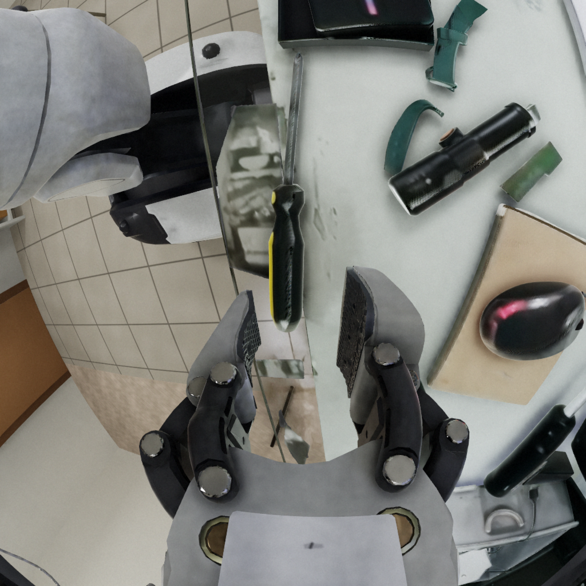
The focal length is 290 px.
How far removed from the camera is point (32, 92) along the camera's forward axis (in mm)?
130

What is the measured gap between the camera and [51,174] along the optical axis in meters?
0.212

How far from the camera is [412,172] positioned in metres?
0.146

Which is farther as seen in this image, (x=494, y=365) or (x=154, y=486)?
(x=494, y=365)

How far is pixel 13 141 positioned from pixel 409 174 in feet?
0.981

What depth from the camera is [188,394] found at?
0.087 metres

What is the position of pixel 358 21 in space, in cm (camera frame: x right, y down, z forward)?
(3.7, -15.5, 11.3)

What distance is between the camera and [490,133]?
12.3 centimetres

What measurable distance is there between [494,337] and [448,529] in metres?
0.154

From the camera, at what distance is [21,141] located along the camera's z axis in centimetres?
14.6

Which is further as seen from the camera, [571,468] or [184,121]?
[184,121]

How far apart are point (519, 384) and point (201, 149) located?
0.851 m

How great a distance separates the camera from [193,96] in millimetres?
672

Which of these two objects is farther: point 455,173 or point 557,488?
point 557,488

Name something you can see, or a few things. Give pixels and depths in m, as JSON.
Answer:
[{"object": "flat black box", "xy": [289, 31], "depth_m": 0.136}, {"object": "short green watch strap", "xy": [398, 152], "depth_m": 0.157}, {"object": "black mouse", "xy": [539, 332], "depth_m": 0.144}, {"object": "small green strip", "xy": [537, 162], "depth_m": 0.133}, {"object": "yellow black screwdriver", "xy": [286, 317], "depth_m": 0.202}, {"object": "black flashlight", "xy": [479, 149], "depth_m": 0.127}]

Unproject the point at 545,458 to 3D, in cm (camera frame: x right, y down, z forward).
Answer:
(26.6, 17.4, 19.3)

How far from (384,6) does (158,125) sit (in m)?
0.717

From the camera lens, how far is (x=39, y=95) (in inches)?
5.47
